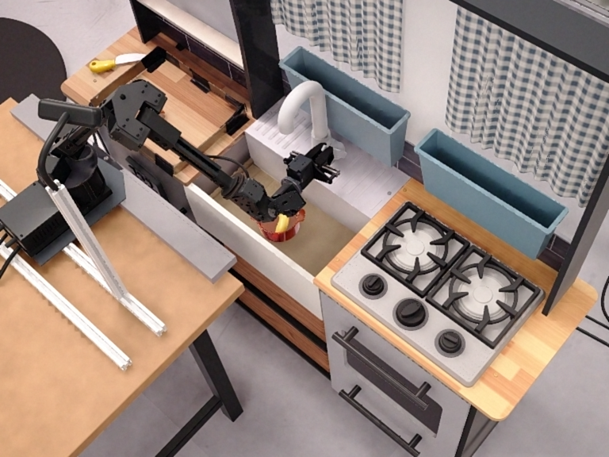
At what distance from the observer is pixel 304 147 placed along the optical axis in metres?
1.493

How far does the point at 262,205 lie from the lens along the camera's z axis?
4.151ft

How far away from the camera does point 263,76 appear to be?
4.814ft

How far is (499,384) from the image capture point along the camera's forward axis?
48.07 inches

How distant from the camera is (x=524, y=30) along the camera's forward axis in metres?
0.898

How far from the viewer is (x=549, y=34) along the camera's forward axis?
892mm

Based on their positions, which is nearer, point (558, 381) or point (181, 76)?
point (181, 76)

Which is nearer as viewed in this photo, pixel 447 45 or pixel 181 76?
pixel 447 45

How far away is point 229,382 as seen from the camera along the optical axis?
1.614m

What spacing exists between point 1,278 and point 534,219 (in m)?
0.935

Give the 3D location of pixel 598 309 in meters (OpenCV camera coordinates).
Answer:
(0.694, 0.190, 1.841)

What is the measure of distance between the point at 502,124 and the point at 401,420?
69.2 centimetres

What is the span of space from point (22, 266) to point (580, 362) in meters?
1.220

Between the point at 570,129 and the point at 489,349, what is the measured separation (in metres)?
0.389

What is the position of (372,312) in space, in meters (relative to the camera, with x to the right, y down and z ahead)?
(0.112, 0.140, 1.292)

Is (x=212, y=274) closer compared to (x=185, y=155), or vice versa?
(x=185, y=155)

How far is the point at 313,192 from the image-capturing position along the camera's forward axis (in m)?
1.497

